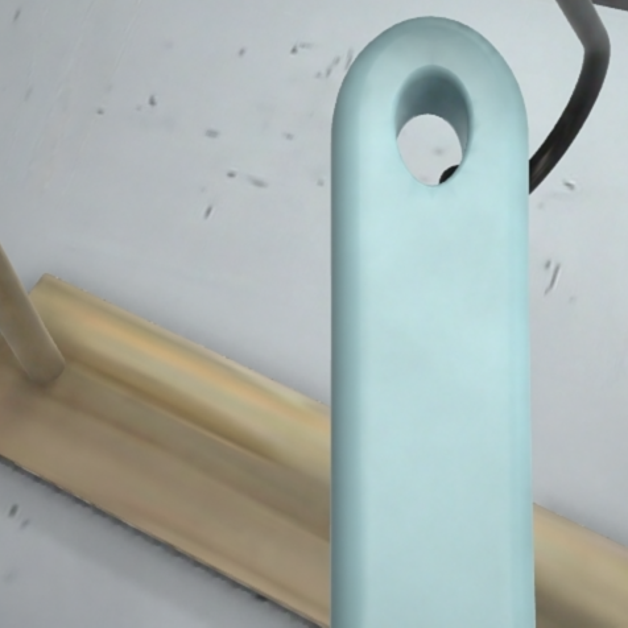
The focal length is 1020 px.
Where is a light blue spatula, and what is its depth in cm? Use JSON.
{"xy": [461, 434], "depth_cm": 10.2}
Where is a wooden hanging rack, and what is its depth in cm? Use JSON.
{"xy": [219, 441], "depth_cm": 42.0}
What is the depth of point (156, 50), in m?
0.559
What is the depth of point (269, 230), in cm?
49.7
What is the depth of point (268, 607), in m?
0.403
